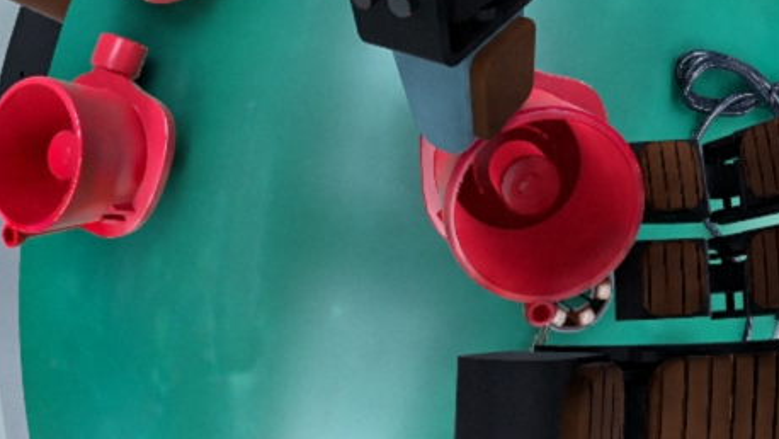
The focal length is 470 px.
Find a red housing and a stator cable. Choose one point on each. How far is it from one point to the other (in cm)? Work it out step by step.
Red housing: at (568, 162), depth ≈ 13.2 cm
Stator cable: at (745, 70), depth ≈ 18.1 cm
Gap in the image plane ≈ 11.6 cm
Depth gap = 18.1 - 13.2 = 4.9 cm
Total distance = sqrt(gap in the image plane^2 + depth gap^2) = sqrt(11.6^2 + 4.9^2) = 12.6 cm
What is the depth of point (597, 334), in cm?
20.0
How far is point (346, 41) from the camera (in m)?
0.164
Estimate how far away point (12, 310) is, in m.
0.776
